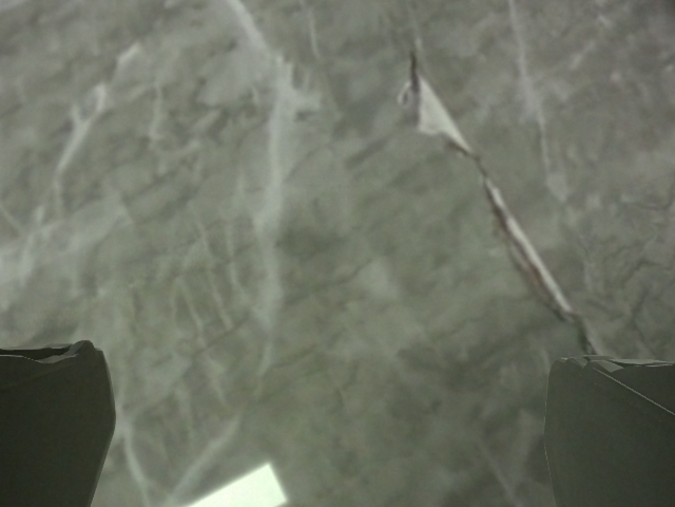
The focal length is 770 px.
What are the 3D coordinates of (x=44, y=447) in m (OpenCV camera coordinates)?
(-0.028, 0.019, 0.075)

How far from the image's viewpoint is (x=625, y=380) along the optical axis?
0.067m

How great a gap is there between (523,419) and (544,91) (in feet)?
0.291

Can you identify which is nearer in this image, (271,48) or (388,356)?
(388,356)

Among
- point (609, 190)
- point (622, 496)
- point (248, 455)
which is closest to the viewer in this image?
point (622, 496)

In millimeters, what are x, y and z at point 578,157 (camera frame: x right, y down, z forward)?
(64, -25, 205)

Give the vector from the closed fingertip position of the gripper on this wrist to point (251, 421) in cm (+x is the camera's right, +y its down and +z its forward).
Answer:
(-1.8, 3.1, 9.5)

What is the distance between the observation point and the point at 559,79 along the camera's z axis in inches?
8.35

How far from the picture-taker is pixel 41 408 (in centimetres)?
7.4

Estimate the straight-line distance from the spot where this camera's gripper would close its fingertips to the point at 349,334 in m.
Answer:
0.102

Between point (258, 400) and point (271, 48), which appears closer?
point (258, 400)

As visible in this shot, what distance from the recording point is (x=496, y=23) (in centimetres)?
21.8

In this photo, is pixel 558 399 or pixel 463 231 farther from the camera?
pixel 463 231

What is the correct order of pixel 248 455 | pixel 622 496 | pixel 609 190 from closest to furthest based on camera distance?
pixel 622 496 → pixel 248 455 → pixel 609 190

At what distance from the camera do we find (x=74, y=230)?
0.652 ft

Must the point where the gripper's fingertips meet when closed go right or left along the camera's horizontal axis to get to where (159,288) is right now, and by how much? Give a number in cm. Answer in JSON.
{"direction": "left", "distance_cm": 4.2}

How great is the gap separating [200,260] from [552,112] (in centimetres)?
10.2

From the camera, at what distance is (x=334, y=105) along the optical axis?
0.688ft

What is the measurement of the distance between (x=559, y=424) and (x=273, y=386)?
0.351 ft

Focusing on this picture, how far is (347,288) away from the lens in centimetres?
19.4

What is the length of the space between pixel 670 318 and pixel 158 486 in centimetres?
13.0

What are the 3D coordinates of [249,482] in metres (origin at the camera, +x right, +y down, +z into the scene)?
(-0.020, 0.053, 0.179)

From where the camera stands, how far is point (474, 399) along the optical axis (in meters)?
0.185

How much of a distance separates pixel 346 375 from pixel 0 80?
0.409ft

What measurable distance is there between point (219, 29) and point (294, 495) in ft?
0.418

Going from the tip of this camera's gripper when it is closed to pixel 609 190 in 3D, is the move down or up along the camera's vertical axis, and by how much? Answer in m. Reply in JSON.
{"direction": "up", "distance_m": 0.025}

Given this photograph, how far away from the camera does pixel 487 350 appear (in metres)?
0.189
